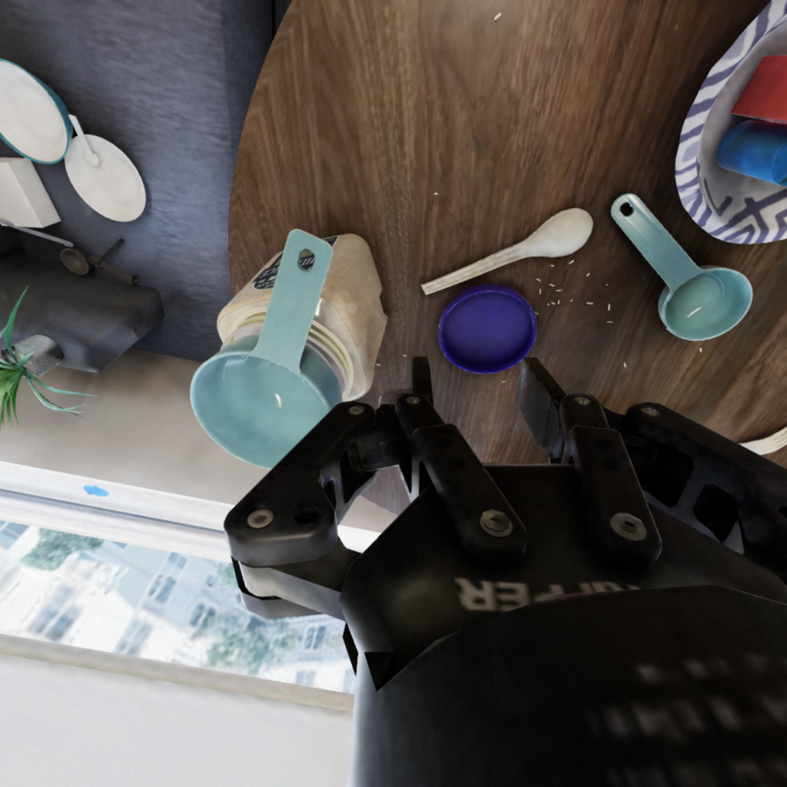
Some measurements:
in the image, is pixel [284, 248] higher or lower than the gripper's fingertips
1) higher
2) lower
1) higher
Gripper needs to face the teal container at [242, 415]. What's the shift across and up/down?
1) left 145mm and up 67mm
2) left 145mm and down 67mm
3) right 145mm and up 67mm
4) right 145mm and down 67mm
2) left 145mm and down 67mm
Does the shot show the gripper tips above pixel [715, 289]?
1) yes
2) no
2) no
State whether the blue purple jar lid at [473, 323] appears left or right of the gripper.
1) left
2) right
2) right
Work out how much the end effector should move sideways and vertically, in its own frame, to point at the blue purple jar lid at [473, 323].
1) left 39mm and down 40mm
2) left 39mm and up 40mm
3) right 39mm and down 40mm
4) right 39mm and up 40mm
3) right 39mm and down 40mm
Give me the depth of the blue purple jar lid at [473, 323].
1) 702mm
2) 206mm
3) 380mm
3) 380mm
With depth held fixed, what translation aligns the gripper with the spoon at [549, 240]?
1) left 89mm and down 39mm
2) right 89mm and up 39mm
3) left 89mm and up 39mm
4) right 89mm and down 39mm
2) right 89mm and up 39mm
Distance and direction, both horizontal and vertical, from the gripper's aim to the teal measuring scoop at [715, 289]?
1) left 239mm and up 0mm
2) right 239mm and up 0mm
2) right 239mm and up 0mm
